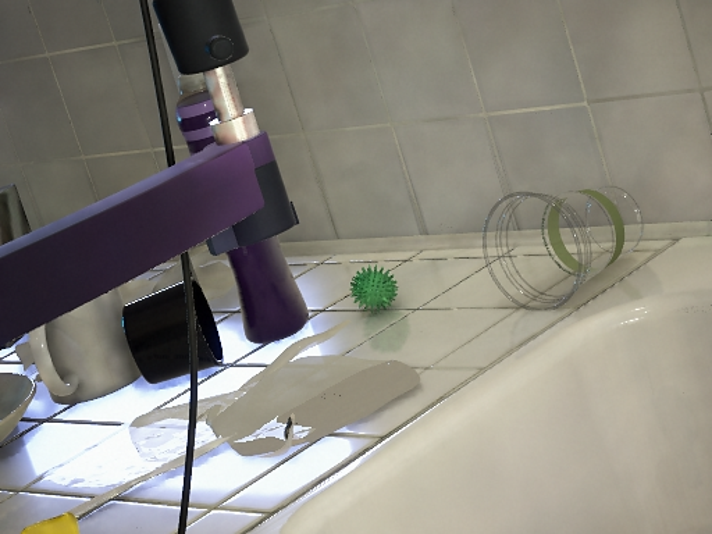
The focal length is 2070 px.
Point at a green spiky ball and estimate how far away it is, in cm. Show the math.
Position in the image: (370, 295)
Edge pixels: (350, 288), (394, 288)
Apparent size = 394 − 350 = 44 px
Actual size ≈ 3.6 cm
Depth = focal length × actual size ÷ apparent size = 2070 × 3.6 ÷ 44 = 169.4 cm
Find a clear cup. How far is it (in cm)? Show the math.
Position in the image: (540, 273)
Edge pixels: (484, 255), (639, 243)
Apparent size = √((639 − 484)² + (255 − 243)²) = 155 px
Actual size ≈ 12.5 cm
Depth = focal length × actual size ÷ apparent size = 2070 × 12.5 ÷ 155 = 166.9 cm
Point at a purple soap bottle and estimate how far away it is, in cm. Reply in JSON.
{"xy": [266, 267], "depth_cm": 167.2}
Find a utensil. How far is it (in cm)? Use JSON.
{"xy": [163, 467], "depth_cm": 146.1}
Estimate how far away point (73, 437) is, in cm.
162.1
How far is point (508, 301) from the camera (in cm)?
161.6
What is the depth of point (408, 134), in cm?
180.5
